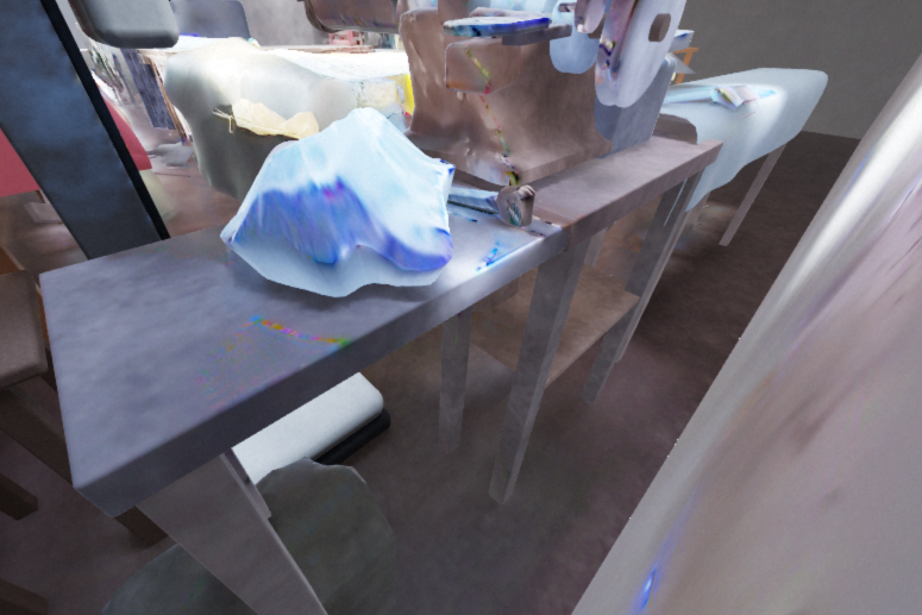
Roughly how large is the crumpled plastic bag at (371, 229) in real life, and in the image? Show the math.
Physical span: about 15.8 cm
Edges: (267, 156), (437, 276)
Span in the image = sqrt((437 - 267)^2 + (276 - 156)^2) = 208 px
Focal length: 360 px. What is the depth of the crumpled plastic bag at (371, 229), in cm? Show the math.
Distance from the camera = focal length * physical span / span in the image = 360 * 15.8 / 208 = 27.3 cm
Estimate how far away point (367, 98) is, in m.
1.13
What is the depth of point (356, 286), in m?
0.29
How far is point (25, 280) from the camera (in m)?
0.68
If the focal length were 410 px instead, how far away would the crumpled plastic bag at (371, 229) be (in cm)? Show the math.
Distance from the camera = focal length * physical span / span in the image = 410 * 15.8 / 208 = 31.1 cm
